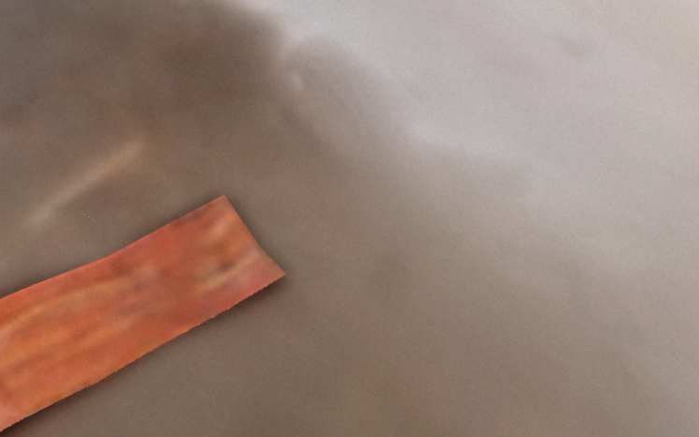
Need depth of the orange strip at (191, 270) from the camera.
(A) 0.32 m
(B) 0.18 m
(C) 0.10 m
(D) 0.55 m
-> B
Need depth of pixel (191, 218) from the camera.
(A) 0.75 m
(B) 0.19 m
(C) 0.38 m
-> B
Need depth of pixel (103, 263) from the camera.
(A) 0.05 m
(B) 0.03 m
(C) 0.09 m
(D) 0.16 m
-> D
